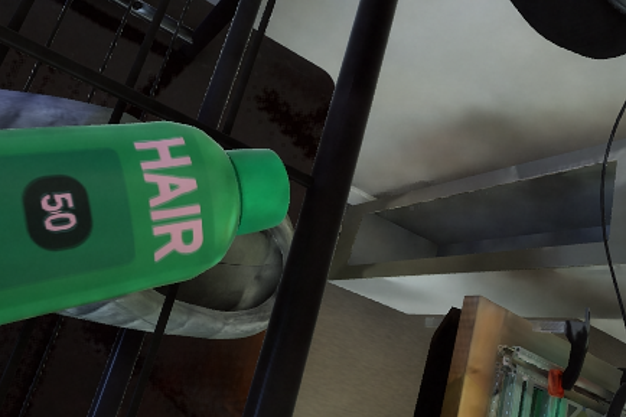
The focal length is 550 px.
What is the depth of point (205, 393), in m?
0.46
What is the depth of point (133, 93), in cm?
14.5
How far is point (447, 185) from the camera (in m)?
1.24
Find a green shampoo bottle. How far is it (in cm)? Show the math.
Position in the image: (46, 227)
Edge pixels: (39, 127), (50, 312)
Apparent size = √((50 - 39)² + (312 - 127)²) = 185 px
Actual size ≈ 3.9 cm
Distance = focal length × actual size / apparent size = 550 × 3.9 / 185 = 11.6 cm
